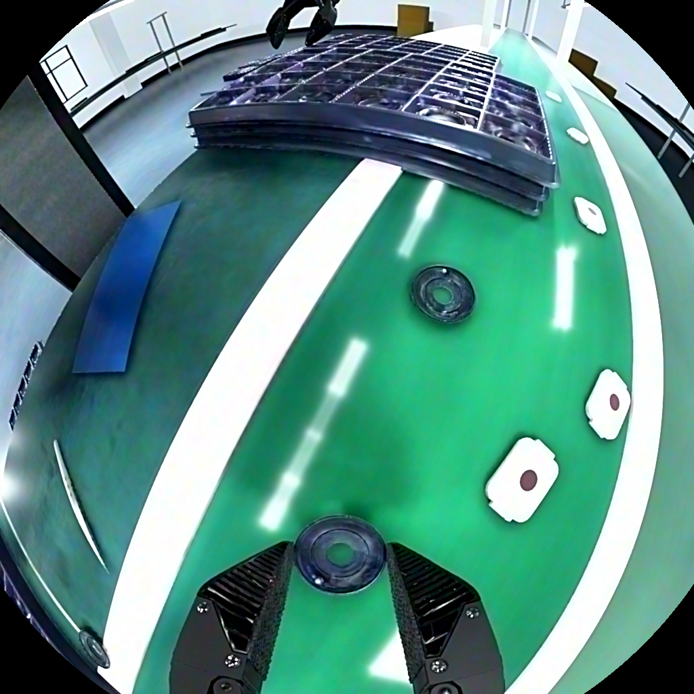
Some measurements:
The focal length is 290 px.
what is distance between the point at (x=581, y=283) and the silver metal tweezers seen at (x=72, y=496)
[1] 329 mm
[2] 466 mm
[2]
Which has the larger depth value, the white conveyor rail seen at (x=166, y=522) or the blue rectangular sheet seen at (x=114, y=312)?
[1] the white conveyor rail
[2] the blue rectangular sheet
[2]
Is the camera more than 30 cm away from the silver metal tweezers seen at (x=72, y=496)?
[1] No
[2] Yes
[1]
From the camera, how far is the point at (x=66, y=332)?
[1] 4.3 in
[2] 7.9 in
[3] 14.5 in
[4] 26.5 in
[2]
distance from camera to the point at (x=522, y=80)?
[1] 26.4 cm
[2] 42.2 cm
[2]
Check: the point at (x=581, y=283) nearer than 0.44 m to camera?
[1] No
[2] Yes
[2]
